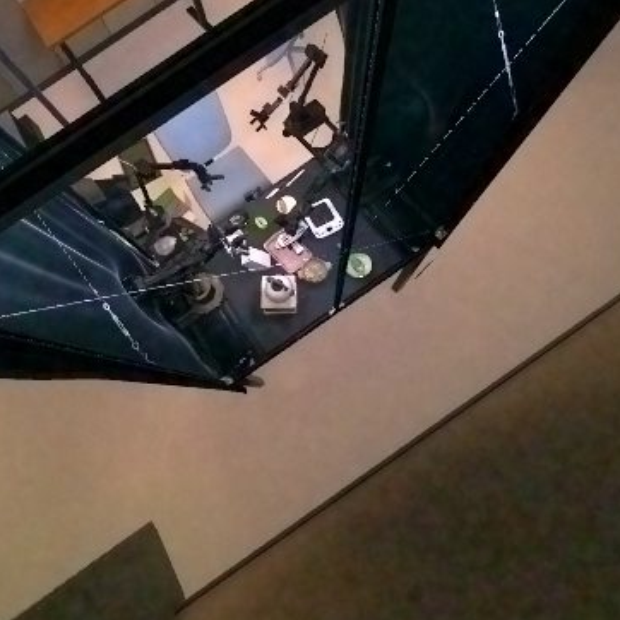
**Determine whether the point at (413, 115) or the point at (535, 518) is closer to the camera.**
the point at (535, 518)

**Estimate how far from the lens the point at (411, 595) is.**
about 0.889 metres

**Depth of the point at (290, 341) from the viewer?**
about 1.465 metres

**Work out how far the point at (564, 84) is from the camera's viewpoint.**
about 0.878 metres

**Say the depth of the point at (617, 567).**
about 0.680 metres

